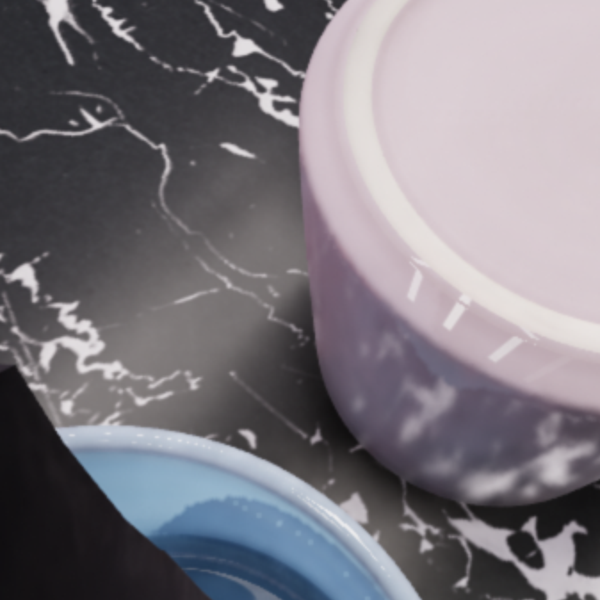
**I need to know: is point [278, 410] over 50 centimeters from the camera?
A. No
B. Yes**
A

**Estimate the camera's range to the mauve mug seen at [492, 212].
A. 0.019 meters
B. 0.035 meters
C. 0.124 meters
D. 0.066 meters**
C

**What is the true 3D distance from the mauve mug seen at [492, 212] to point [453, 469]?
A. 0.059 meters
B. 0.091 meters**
A

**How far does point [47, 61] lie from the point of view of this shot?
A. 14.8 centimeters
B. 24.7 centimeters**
B

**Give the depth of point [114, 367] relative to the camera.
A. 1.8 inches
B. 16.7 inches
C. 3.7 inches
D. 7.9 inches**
D

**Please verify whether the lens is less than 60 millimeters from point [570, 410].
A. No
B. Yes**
A

